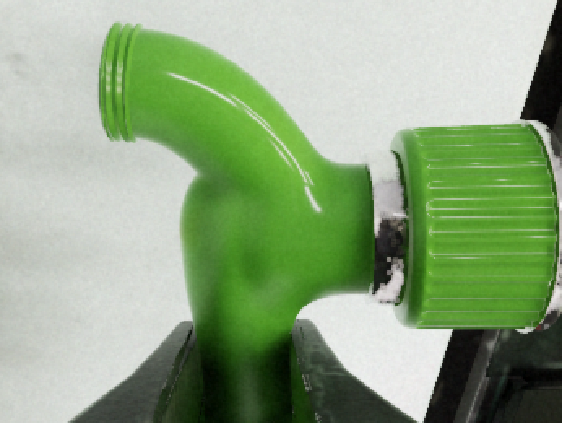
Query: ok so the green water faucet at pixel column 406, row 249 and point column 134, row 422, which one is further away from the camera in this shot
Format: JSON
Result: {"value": "green water faucet at pixel column 406, row 249"}
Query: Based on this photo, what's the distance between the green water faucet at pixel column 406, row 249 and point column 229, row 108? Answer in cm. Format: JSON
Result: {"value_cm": 3.7}
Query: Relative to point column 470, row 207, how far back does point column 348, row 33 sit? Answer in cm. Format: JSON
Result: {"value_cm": 7.6}
